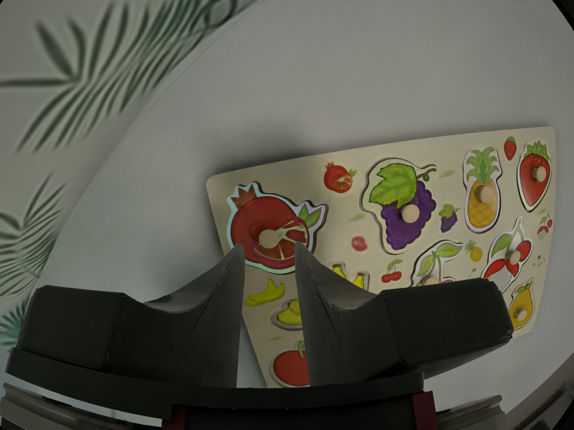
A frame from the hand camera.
Question: camera to the spot at x=287, y=365 longer than camera to the spot at x=273, y=211? Reply YES or NO.
Answer: YES

Question: Taking depth into account, what's the distance between the spot at x=365, y=187 and the fruit puzzle board located at x=331, y=175? Roughly is fine.
Answer: Roughly 1 inch

Question: What's the camera's distance to the spot at x=280, y=89? Roughly is fine.
Answer: Roughly 7 inches

Question: What's the distance to the fruit puzzle board located at x=331, y=175 from the camera position? Roughly is fine.
Answer: Roughly 7 inches

